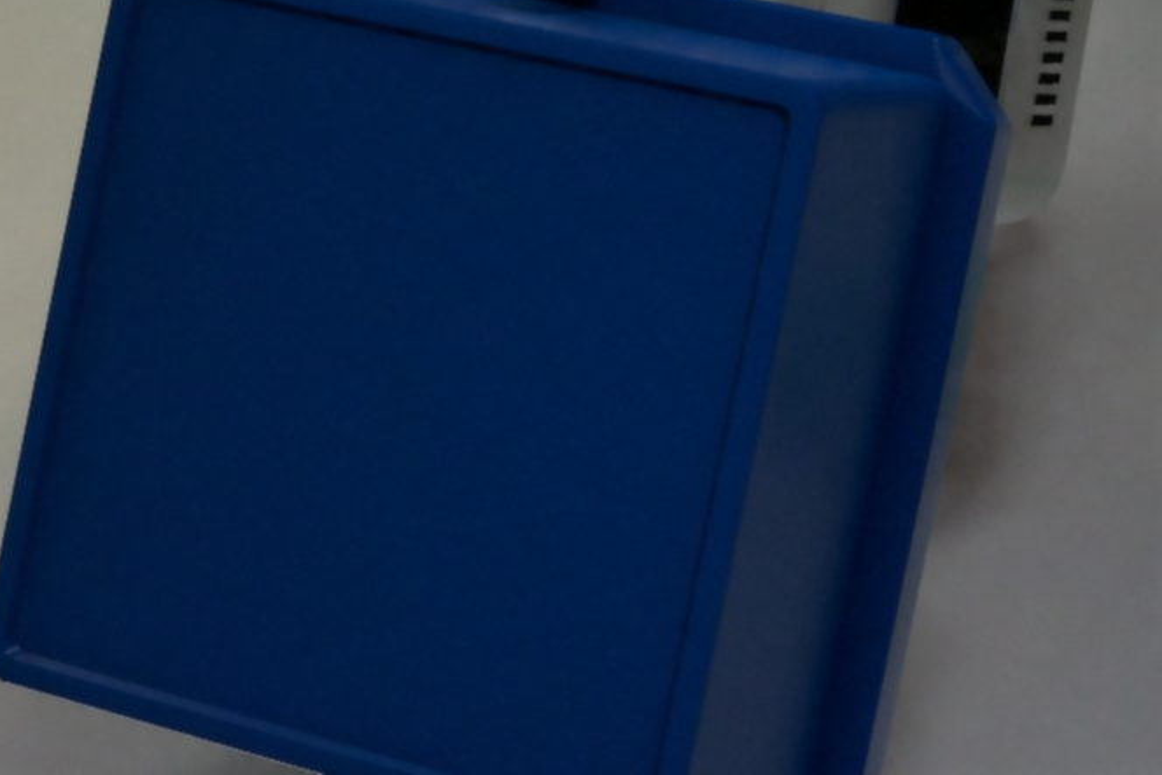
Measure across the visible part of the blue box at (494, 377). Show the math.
Real size ≈ 11.5 cm
Endpoints: (52, 288), (942, 467)
Apparent size = √((942 - 52)² + (467 - 288)²) = 908 px
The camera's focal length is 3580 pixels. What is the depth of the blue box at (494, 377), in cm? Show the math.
Depth = focal length · real size / apparent size = 3580 · 11.5 / 908 = 45.3 cm
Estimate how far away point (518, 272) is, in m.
0.43
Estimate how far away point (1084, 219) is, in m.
0.64
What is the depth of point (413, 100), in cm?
43.5
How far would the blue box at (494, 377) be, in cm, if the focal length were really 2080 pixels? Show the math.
Depth = focal length · real size / apparent size = 2080 · 11.5 / 908 = 26.3 cm
